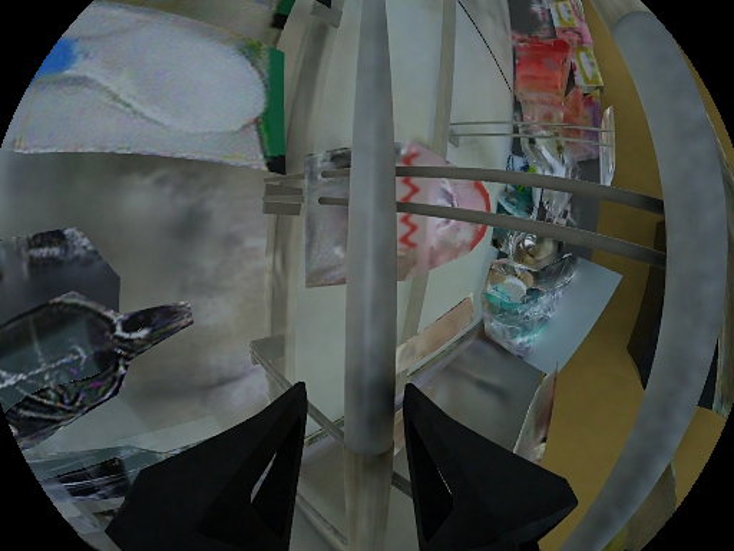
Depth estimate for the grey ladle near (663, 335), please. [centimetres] 3.5cm.
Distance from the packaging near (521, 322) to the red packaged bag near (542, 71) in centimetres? 91.5cm.
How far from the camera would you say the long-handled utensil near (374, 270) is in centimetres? 9.3cm.
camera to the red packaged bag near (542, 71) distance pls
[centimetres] 62.9cm.
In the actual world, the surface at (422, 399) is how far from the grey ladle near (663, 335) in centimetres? 7.7cm.
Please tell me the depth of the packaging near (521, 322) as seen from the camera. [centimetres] 68.6cm.
